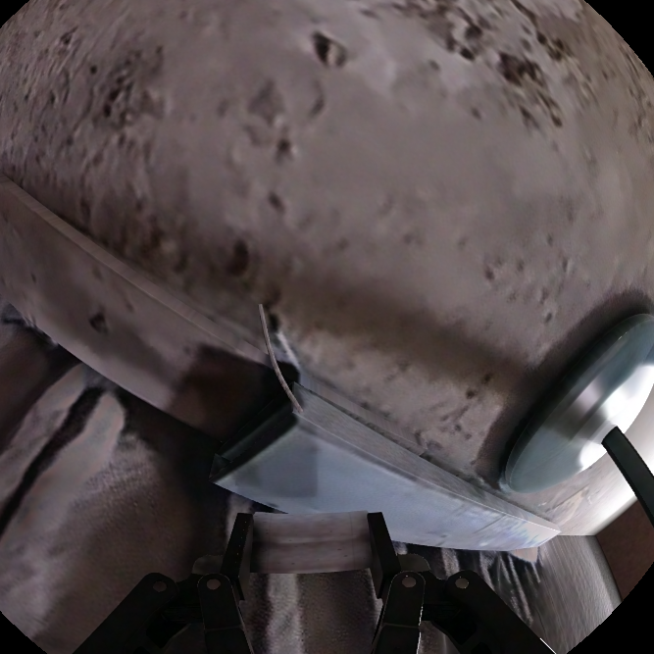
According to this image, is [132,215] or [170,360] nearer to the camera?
[132,215]

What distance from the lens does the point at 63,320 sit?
0.139 m

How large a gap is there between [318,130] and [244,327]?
0.113 meters

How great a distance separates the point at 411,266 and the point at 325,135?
0.081 metres

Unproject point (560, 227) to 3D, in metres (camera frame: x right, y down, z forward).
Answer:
(0.155, -0.063, 0.142)

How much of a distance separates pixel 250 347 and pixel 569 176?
0.766 feet

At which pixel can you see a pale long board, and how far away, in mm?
(68, 282), 128 mm

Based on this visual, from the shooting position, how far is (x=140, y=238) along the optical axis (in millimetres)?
132

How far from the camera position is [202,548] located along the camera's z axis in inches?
5.81

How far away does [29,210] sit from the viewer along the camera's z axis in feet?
0.332

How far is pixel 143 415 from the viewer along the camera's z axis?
0.178 meters

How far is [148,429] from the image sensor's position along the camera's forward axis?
0.579 ft

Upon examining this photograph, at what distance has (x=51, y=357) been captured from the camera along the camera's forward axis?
15.5 cm

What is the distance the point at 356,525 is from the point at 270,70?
0.700ft

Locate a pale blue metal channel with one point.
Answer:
[281, 453]

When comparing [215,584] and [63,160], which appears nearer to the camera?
[215,584]

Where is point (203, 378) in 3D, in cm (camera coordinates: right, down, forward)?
(-7.5, 3.2, 16.6)

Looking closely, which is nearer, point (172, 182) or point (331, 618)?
point (172, 182)

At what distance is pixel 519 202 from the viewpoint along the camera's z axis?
13.5 cm
